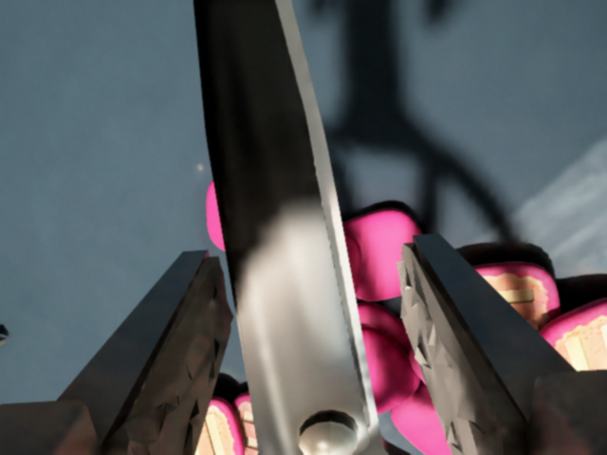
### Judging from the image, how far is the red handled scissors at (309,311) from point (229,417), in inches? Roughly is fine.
7 inches

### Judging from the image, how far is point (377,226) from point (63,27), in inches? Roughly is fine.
7 inches

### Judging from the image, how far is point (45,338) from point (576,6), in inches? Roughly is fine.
12 inches

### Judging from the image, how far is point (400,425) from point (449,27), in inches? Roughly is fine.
7 inches

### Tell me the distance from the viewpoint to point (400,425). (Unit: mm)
203 millimeters

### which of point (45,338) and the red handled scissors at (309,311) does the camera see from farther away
point (45,338)

